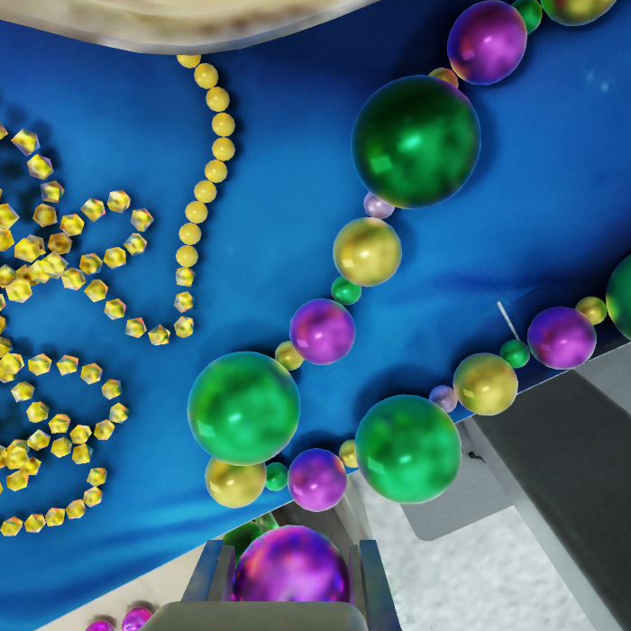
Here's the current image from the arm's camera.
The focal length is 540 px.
Let me know the depth of the spot at <551, 184>. Measure in inches. Just the number.
9.6
Has the spot at <109, 544> got more than 8 inches of space between it and the camera?
Yes
Compute the depth of the spot at <531, 468> in camera coordinates. Measure in inches. Just the number.
24.5
please estimate depth for the spot at <115, 79>
Measure in inches. Just the number.
8.5
